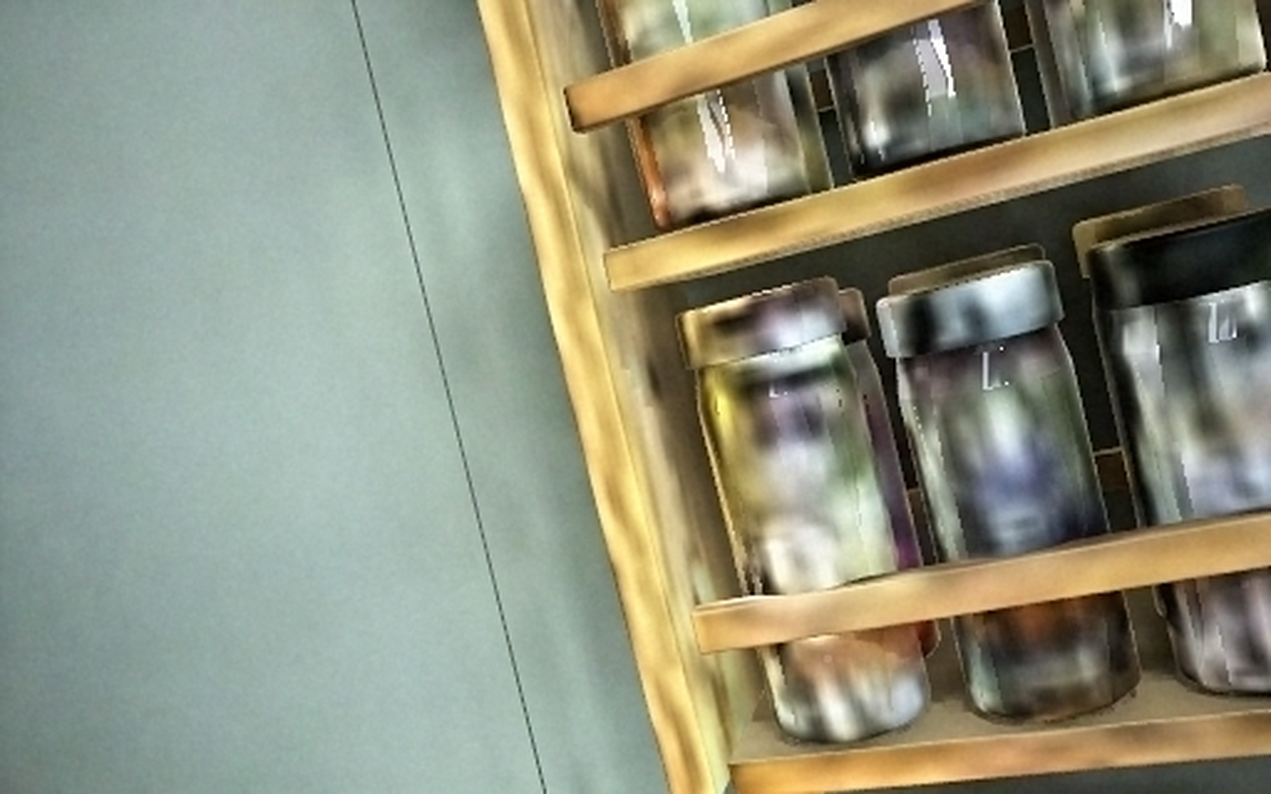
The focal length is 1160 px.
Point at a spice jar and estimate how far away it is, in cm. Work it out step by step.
Location: (755, 415)
Edges: (753, 295), (826, 587)
Span in the image = √((826 - 753)² + (587 - 295)²) = 301 px
Actual span ≈ 7.0 cm
Distance from the camera = focal length · actual span / span in the image = 1160 · 7.0 / 301 = 27.0 cm
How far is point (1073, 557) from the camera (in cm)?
25.1
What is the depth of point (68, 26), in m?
0.410
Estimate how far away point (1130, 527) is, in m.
0.340
